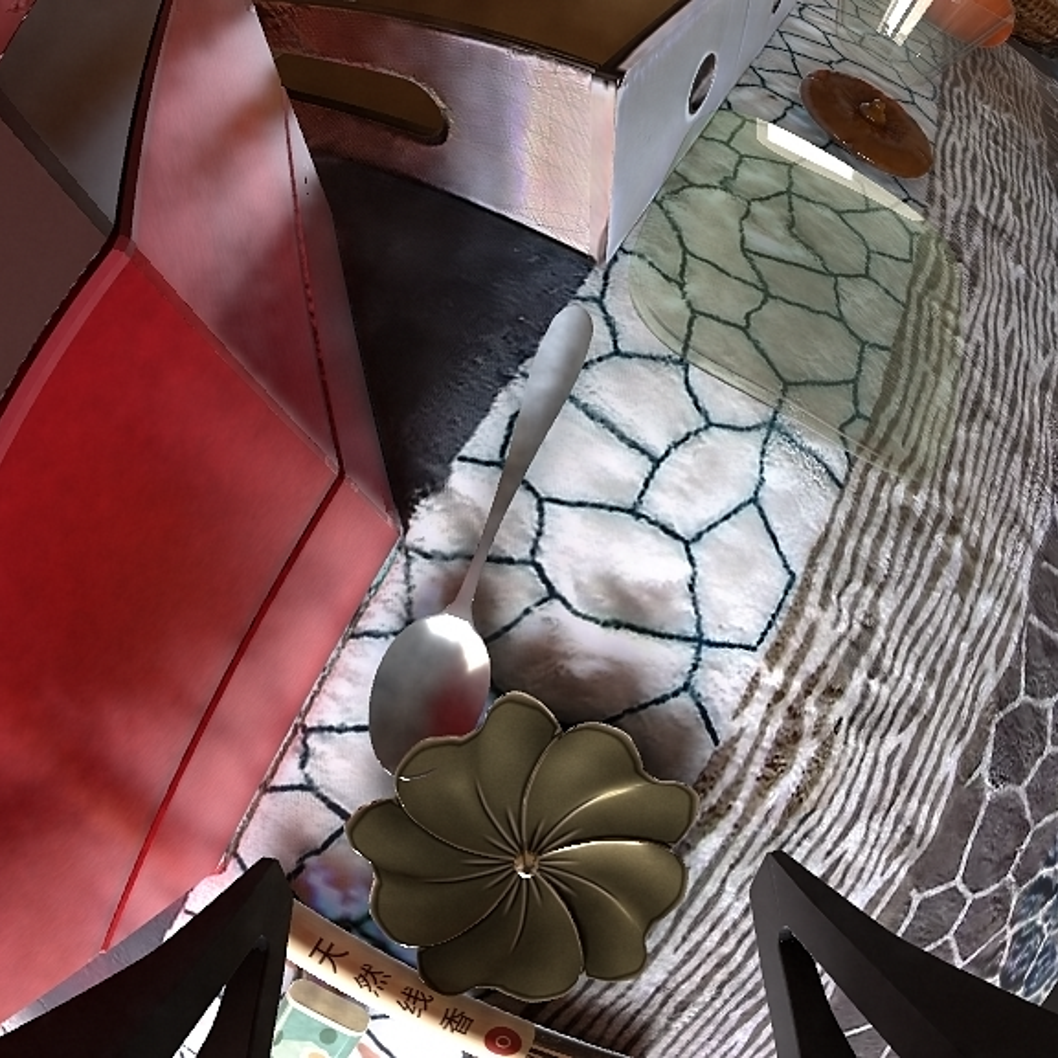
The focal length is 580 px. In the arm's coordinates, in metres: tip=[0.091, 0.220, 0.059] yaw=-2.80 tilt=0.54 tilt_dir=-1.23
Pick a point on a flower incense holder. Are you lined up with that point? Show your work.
Flower incense holder: pixel (551, 888)
Spot straight below the gripper: (519, 831)
Offset right in the image ≈ 0.008 m
Offset up in the image ≈ -0.016 m
Image right, in the arm's axes = (cos(yaw), sin(yaw)) = (cos(-2.80), sin(-2.80)) = (-0.942, -0.335)
Image up, in the arm's axes = (-sin(yaw), cos(yaw)) = (0.335, -0.942)
Move = offset right × image right + offset up × image up = 0.008 × (-0.942, -0.335) + (-0.016) × (0.335, -0.942) = (-0.013, 0.012) m
Goal = tip + move = (0.091, 0.220) + (-0.013, 0.012) = (0.078, 0.232) m
Length of the move = √((-0.013)² + 0.012²) = 0.018 m
Lined up (within 0.02 m)? 0.018 < 0.02, so yes
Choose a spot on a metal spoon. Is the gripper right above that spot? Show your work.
Metal spoon: pixel (438, 652)
Spot straight below the gripper: (519, 831)
Offset right in the image ≈ -0.019 m
Offset up in the image ≈ 0.044 m
Image right, in the arm's axes = (cos(yaw), sin(yaw)) = (cos(-2.80), sin(-2.80)) = (-0.942, -0.335)
Image up, in the arm's axes = (-sin(yaw), cos(yaw)) = (0.335, -0.942)
Move = offset right × image right + offset up × image up = -0.019 × (-0.942, -0.335) + 0.044 × (0.335, -0.942) = (0.033, -0.035) m
Goal = tip + move = (0.091, 0.220) + (0.033, -0.035) = (0.124, 0.185) m
Length of the move = √(0.033² + (-0.035)²) = 0.048 m
Lined up (within 0.02 m)? 0.048 ≥ 0.02, so no
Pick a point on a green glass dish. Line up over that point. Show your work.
Green glass dish: pixel (836, 320)
Spot straight below the gripper: (519, 831)
Offset right in the image ≈ 0.098 m
Offset up in the image ≈ 0.138 m
Image right, in the arm's axes = (cos(yaw), sin(yaw)) = (cos(-2.80), sin(-2.80)) = (-0.942, -0.335)
Image up, in the arm's axes = (-sin(yaw), cos(yaw)) = (0.335, -0.942)
Move = offset right × image right + offset up × image up = 0.098 × (-0.942, -0.335) + 0.138 × (0.335, -0.942) = (-0.046, -0.163) m
Goal = tip + move = (0.091, 0.220) + (-0.046, -0.163) = (0.045, 0.057) m
Length of the move = √((-0.046)² + (-0.163)²) = 0.169 m
Lined up already (within 0.02 m)? 0.169 ≥ 0.02, so no
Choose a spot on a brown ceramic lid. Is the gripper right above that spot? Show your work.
Brown ceramic lid: pixel (842, 105)
Spot straight below the gripper: (519, 831)
Offset right in the image ≈ 0.133 m
Offset up in the image ≈ 0.247 m
Image right, in the arm's axes = (cos(yaw), sin(yaw)) = (cos(-2.80), sin(-2.80)) = (-0.942, -0.335)
Image up, in the arm's axes = (-sin(yaw), cos(yaw)) = (0.335, -0.942)
Move = offset right × image right + offset up × image up = 0.133 × (-0.942, -0.335) + 0.247 × (0.335, -0.942) = (-0.043, -0.277) m
Goal = tip + move = (0.091, 0.220) + (-0.043, -0.277) = (0.048, -0.057) m
Length of the move = √((-0.043)² + (-0.277)²) = 0.280 m
Lined up (within 0.02 m)? 0.280 ≥ 0.02, so no
